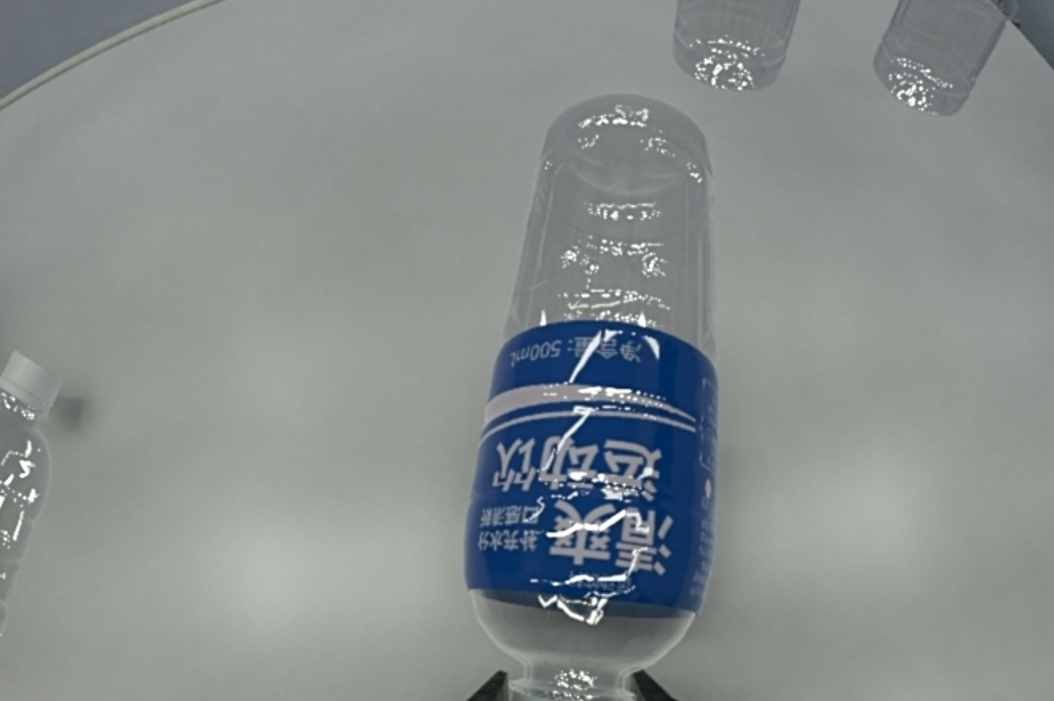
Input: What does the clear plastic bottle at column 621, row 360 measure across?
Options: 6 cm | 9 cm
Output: 6 cm
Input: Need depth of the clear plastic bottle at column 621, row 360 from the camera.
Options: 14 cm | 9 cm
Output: 14 cm
